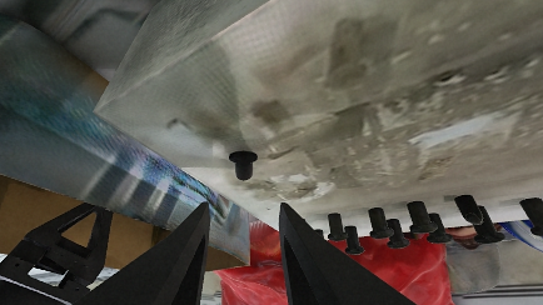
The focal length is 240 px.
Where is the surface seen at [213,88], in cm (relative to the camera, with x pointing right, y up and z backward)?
(-2.4, 2.5, -8.9)

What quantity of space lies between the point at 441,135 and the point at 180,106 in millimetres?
116

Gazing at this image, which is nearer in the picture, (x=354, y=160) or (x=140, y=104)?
(x=140, y=104)

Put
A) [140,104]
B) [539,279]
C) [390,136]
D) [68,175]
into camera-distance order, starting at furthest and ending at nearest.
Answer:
[539,279] > [68,175] > [390,136] > [140,104]

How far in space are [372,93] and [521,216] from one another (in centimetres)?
18.9

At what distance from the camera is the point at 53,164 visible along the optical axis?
140mm

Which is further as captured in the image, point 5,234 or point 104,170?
point 5,234

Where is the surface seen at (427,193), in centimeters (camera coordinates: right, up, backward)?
(9.5, -2.6, -16.8)

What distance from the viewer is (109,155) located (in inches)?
7.04

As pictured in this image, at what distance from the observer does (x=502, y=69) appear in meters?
0.092

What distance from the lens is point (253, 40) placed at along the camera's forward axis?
0.247ft

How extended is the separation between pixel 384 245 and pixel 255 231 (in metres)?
0.213

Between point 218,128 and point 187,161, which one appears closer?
point 218,128

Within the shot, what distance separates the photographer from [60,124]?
0.497 feet

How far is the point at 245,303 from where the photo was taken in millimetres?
497

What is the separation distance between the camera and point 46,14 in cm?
14.9

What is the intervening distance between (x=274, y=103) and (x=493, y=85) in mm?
76

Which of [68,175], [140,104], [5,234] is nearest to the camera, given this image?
[140,104]

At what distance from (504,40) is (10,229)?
1.621 feet

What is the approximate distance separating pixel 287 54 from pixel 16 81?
18.4cm

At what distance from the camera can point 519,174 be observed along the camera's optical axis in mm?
150

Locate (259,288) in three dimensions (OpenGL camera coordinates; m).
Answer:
(-0.031, -0.259, -0.450)

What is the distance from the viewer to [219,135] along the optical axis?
0.112m
